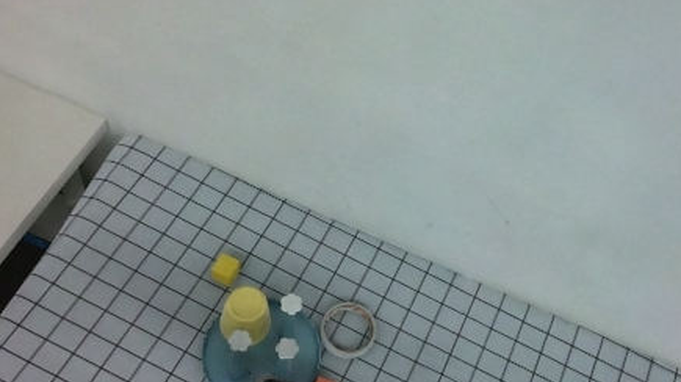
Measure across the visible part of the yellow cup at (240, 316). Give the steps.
True span ≈ 7.1 cm
Edges: (220, 316), (269, 316)
Span in pixels = 269 - 220 = 49 px
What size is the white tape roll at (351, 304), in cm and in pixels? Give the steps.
True span ≈ 9.4 cm
Edges: (348, 302), (348, 358)
Span in pixels = 358 - 302 = 56 px
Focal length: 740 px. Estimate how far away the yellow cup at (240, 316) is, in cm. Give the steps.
Distance from the camera = focal length · true span / span in pixels = 740 · 7.1 / 49 = 107.2 cm
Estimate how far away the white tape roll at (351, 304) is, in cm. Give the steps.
Distance from the camera = focal length · true span / span in pixels = 740 · 9.4 / 56 = 124.2 cm
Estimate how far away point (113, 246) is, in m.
1.215
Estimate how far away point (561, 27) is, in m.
0.828
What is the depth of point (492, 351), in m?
1.261
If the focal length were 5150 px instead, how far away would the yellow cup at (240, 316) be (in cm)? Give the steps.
Distance from the camera = focal length · true span / span in pixels = 5150 · 7.1 / 49 = 746.2 cm
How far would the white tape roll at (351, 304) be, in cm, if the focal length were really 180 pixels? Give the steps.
Distance from the camera = focal length · true span / span in pixels = 180 · 9.4 / 56 = 30.2 cm
